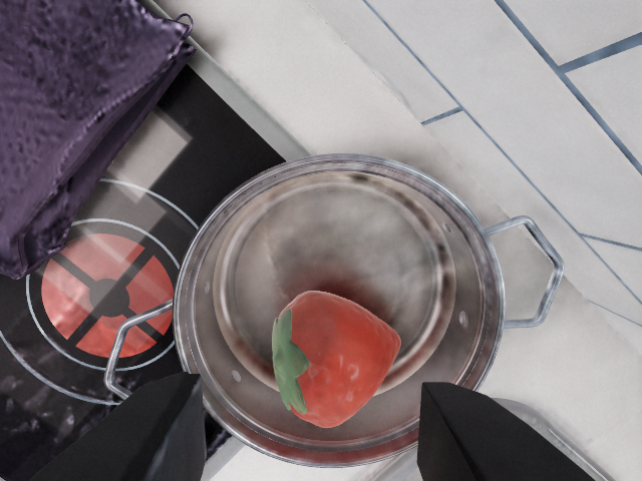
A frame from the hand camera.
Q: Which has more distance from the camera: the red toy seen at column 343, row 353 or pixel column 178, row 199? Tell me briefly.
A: Pixel column 178, row 199 is the farther one.
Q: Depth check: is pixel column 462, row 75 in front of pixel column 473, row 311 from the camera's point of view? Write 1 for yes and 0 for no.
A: 1
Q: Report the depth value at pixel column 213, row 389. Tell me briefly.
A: Estimated at 0.114 m.
